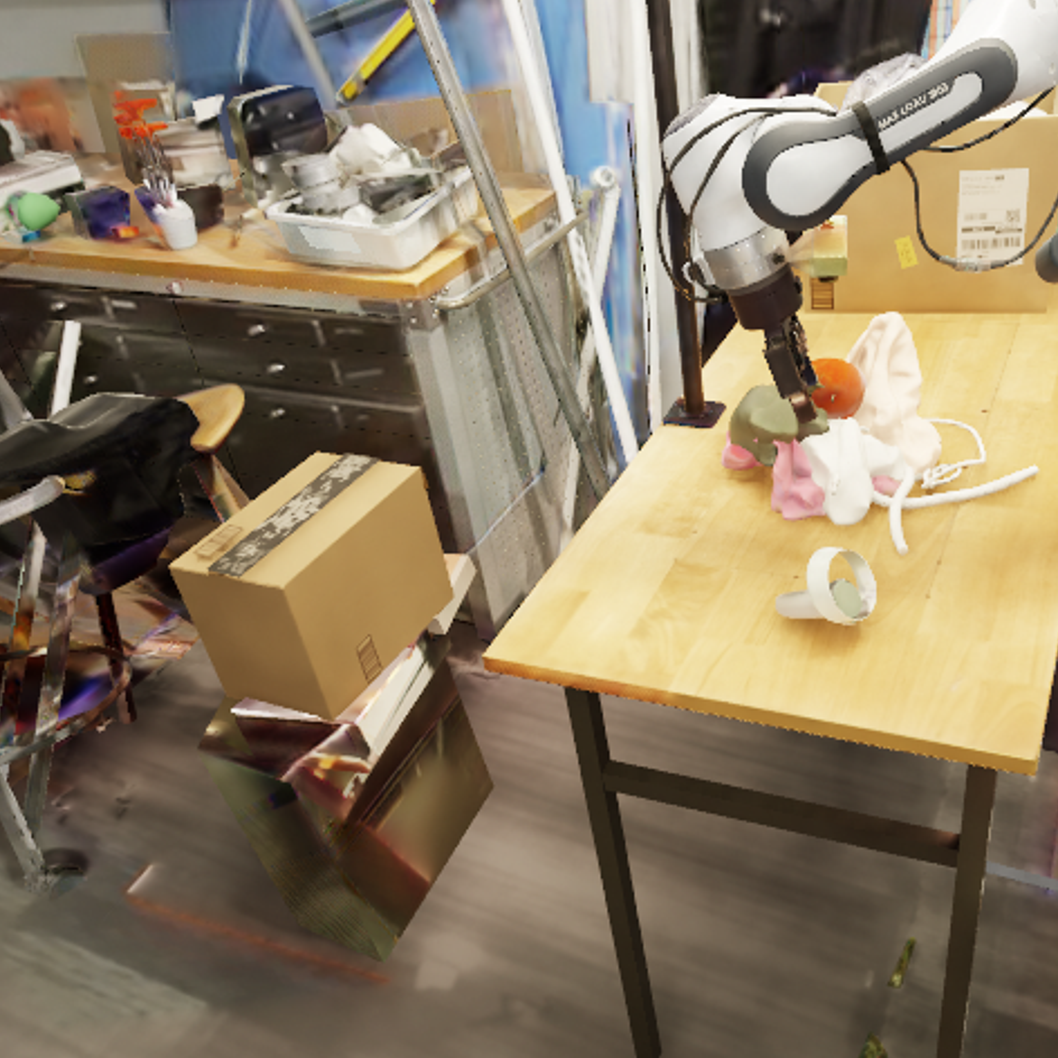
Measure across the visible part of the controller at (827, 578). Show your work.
Physical size ~ 7.3 cm
Endpoints: (823, 616), (832, 547)
Size in the image = sqrt((832 - 823)**2 + (616 - 547)**2) = 70 px
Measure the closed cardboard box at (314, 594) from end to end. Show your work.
Physical size ~ 41.3 cm
Endpoints: (215, 671), (430, 506)
Size in the image = sqrt((430 - 215)**2 + (671 - 506)**2) = 271 px
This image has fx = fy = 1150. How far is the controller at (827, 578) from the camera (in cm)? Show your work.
Distance from the camera = focal length * physical size / size in the image = 1150 * 7.3 / 70 = 119.9 cm
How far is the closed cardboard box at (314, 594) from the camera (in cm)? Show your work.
Distance from the camera = focal length * physical size / size in the image = 1150 * 41.3 / 271 = 175.3 cm
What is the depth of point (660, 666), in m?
1.239
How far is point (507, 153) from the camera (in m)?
2.605
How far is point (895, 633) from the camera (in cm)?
124.4
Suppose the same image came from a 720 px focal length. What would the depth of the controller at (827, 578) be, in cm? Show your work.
Distance from the camera = focal length * physical size / size in the image = 720 * 7.3 / 70 = 75.1 cm
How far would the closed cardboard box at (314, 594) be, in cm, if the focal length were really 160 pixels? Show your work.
Distance from the camera = focal length * physical size / size in the image = 160 * 41.3 / 271 = 24.4 cm
